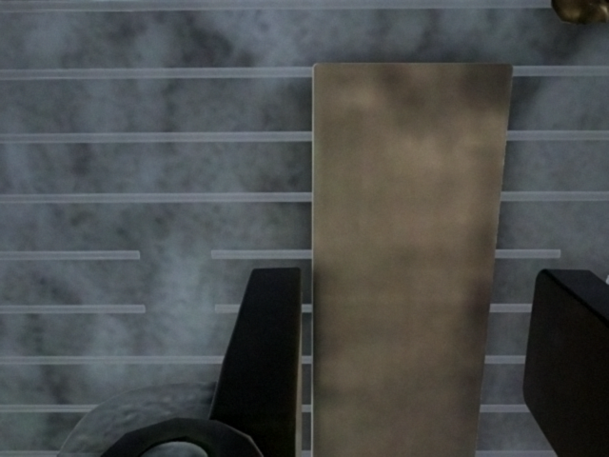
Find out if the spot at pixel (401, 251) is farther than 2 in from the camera Yes.
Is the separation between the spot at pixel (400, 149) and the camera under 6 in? Yes.
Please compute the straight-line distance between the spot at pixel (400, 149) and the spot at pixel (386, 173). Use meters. Looks like 0.004 m.
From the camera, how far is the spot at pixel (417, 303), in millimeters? Around 80 mm.
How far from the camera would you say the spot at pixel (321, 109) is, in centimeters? It's about 7.3 cm away.
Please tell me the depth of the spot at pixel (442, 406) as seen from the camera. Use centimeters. Somewhere near 8.5 cm.
